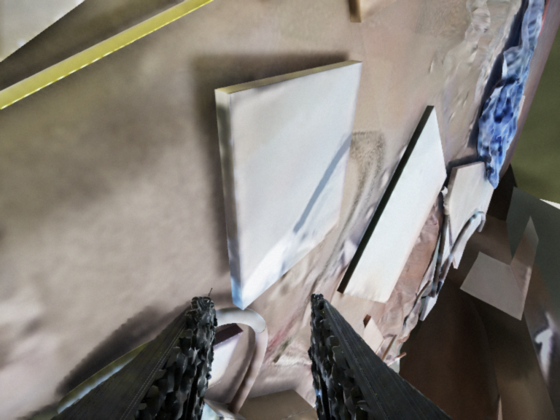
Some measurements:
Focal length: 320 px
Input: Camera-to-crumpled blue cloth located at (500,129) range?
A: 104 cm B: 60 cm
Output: B
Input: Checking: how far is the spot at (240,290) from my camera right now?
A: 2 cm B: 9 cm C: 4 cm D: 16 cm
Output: D
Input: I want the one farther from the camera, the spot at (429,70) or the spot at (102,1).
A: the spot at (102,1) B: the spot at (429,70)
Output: B
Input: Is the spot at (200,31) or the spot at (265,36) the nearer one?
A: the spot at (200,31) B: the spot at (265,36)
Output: A
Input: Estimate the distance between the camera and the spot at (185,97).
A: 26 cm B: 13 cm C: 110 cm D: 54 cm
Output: B
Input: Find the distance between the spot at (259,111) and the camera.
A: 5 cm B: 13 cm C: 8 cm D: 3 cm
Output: B
